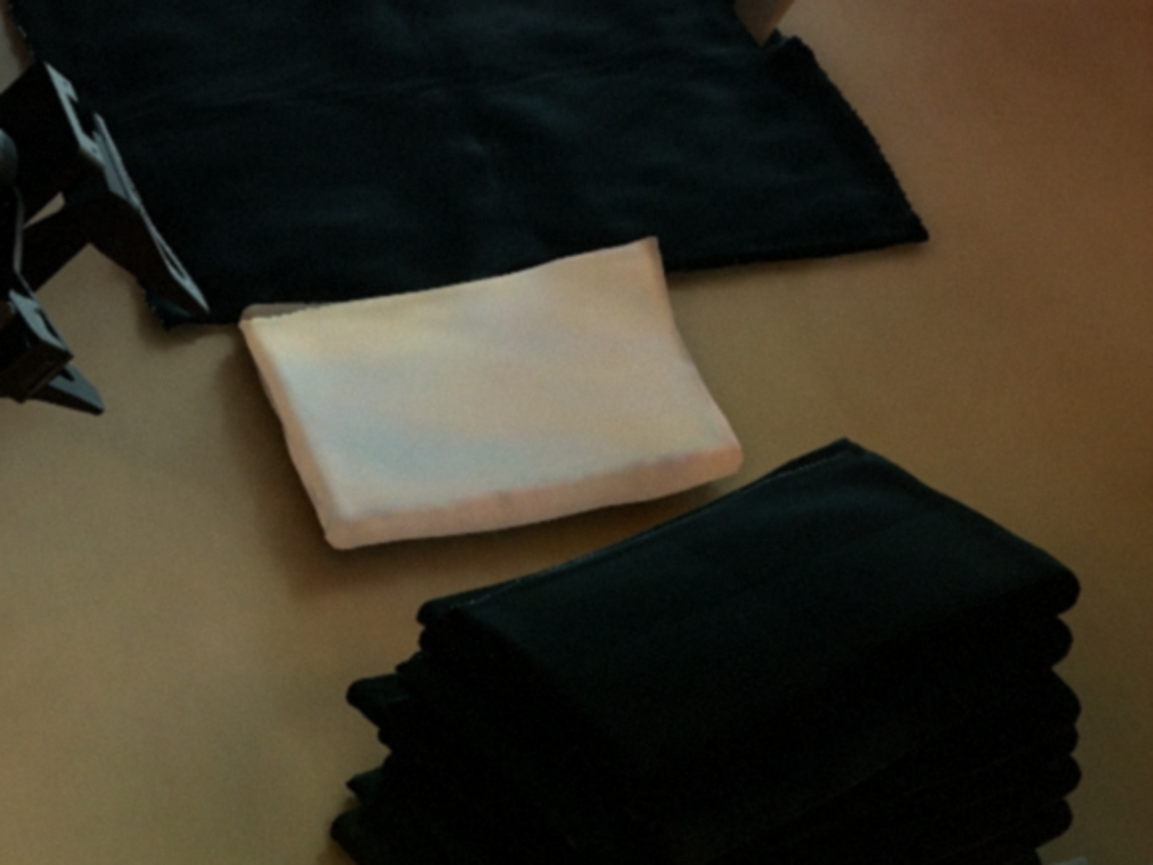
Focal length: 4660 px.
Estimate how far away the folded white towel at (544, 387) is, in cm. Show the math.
Physical size ≈ 16.0 cm
Opposite edges: (284, 432), (693, 362)
Size in the image = sqrt((693 - 284)^2 + (432 - 362)^2) = 415 px
Depth = focal length * physical size / size in the image = 4660 * 16.0 / 415 = 179.7 cm
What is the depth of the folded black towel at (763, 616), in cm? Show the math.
Physical size ≈ 16.8 cm
Opposite edges: (527, 710), (997, 524)
Size in the image = sqrt((997 - 527)^2 + (710 - 524)^2) = 505 px
Depth = focal length * physical size / size in the image = 4660 * 16.8 / 505 = 155.0 cm
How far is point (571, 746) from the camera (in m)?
1.442
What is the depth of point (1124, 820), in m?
1.567
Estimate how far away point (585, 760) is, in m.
1.437
